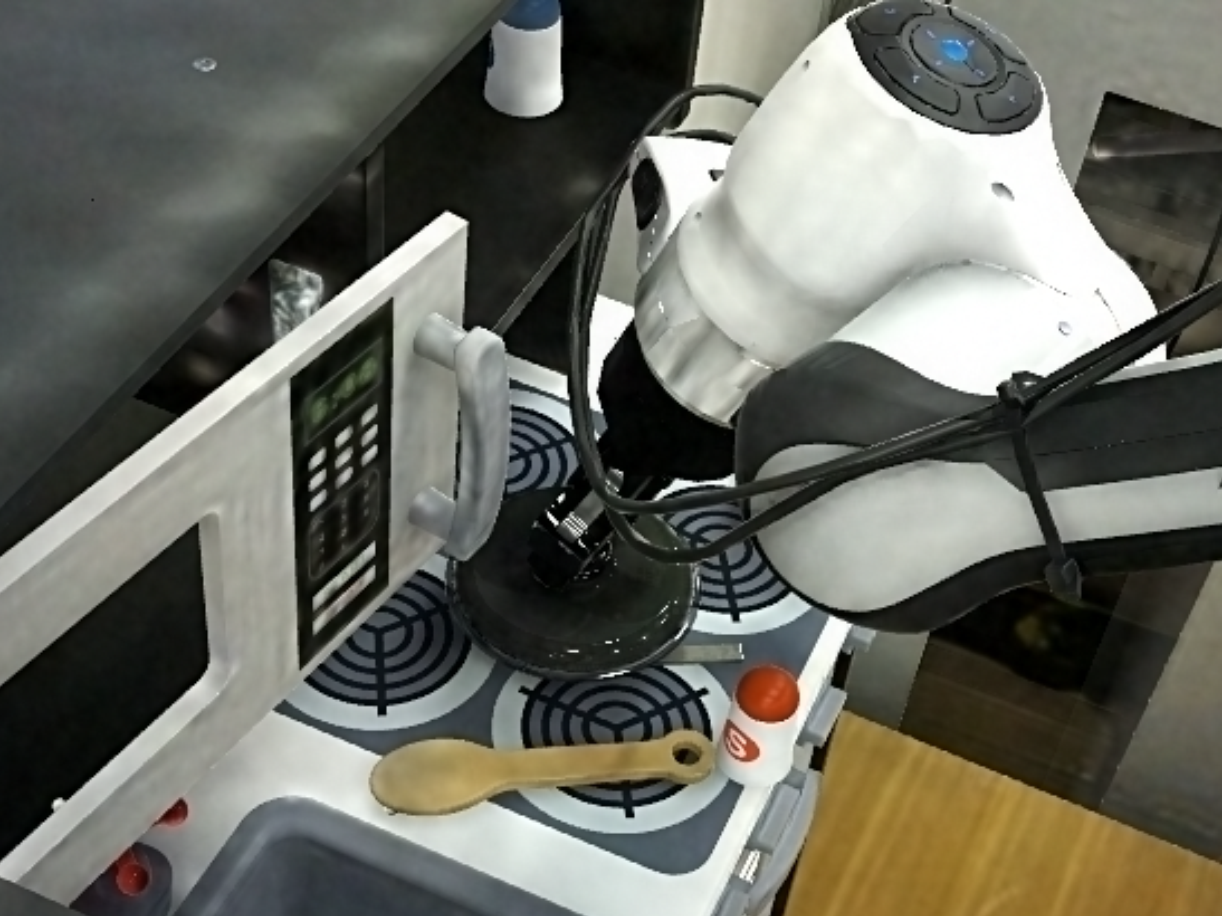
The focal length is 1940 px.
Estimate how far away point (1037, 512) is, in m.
0.58
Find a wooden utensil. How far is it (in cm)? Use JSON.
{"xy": [427, 774], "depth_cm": 88.1}
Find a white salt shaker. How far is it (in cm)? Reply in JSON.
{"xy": [776, 693], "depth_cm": 87.5}
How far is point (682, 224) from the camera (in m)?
0.74
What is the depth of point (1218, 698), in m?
1.60
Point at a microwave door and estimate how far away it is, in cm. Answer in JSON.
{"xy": [61, 742], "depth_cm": 55.8}
